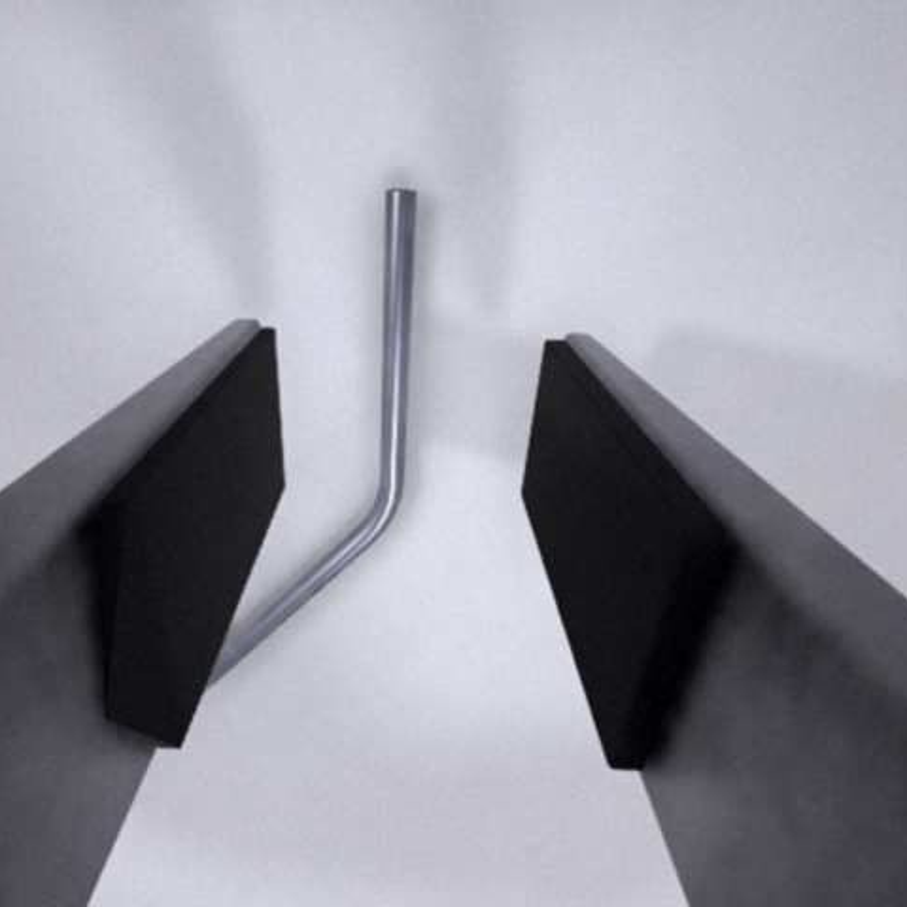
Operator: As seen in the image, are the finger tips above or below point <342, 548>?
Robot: above
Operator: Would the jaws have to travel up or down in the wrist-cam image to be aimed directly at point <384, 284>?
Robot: up
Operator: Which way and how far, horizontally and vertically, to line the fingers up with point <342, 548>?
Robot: 0.017 metres left; 0.050 metres down
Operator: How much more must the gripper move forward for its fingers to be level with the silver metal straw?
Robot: approximately 0.031 metres
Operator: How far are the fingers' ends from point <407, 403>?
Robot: approximately 0.034 metres
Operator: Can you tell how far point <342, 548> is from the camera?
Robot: approximately 0.145 metres
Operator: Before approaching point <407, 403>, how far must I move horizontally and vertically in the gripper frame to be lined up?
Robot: 0.001 metres left; 0.011 metres down
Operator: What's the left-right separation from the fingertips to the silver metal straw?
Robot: 0.004 metres left
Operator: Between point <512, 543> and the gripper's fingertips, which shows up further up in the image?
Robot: the gripper's fingertips
